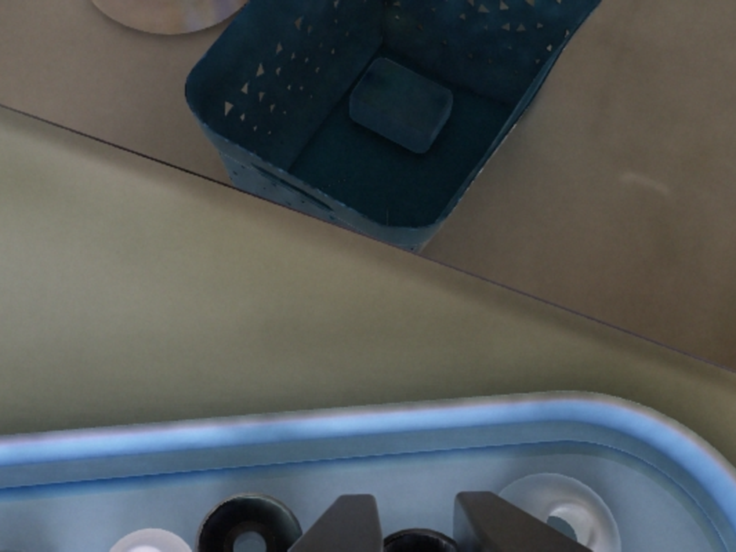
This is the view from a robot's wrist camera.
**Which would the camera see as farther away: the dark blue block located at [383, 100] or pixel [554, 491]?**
The dark blue block located at [383, 100].

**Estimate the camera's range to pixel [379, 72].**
Roughly 103.9 centimeters.

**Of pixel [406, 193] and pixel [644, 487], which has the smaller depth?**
Pixel [644, 487].

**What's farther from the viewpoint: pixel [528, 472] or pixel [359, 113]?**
Pixel [359, 113].

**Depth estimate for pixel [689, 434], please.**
Roughly 13.5 centimeters.

